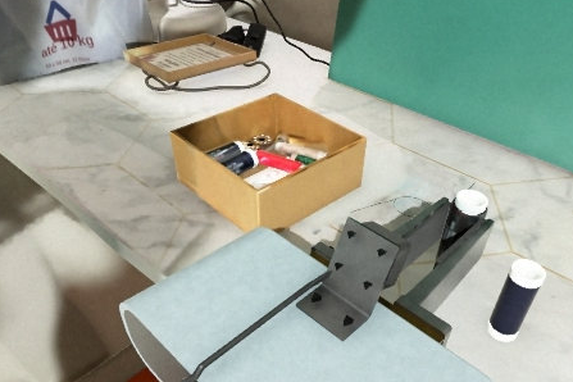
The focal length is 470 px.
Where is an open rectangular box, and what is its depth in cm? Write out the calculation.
Position in the image: (215, 189)
Opposite edges: (195, 192), (357, 133)
Apparent span = √((357 − 195)² + (192 − 133)²) = 172 px
True span ≈ 15.4 cm
Distance from the camera = focal length × true span / apparent span = 470 × 15.4 / 172 = 42.1 cm
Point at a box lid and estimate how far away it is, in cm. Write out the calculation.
Position in the image: (167, 66)
Opposite edges: (141, 68), (243, 46)
Apparent span = √((243 − 141)² + (68 − 46)²) = 104 px
True span ≈ 14.4 cm
Distance from the camera = focal length × true span / apparent span = 470 × 14.4 / 104 = 65.1 cm
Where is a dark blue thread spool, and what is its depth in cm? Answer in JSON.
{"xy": [524, 282], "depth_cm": 27.4}
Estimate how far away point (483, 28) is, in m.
0.474
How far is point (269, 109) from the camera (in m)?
0.478
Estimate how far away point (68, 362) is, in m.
1.040
